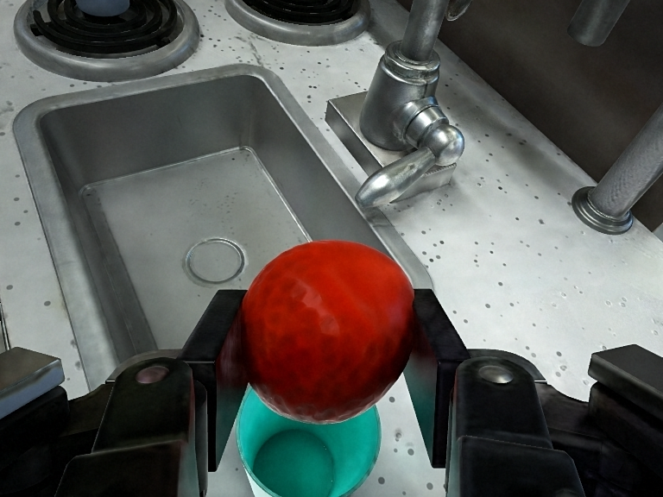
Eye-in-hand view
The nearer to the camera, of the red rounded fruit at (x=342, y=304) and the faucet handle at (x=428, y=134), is the red rounded fruit.
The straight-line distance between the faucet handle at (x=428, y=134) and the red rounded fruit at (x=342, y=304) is 22.0 cm.
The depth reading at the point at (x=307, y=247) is 10.5 cm.
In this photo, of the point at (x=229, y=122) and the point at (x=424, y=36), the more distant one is the point at (x=229, y=122).
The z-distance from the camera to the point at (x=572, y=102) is 36.1 cm.
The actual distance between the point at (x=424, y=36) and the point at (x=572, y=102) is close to 15.5 cm.
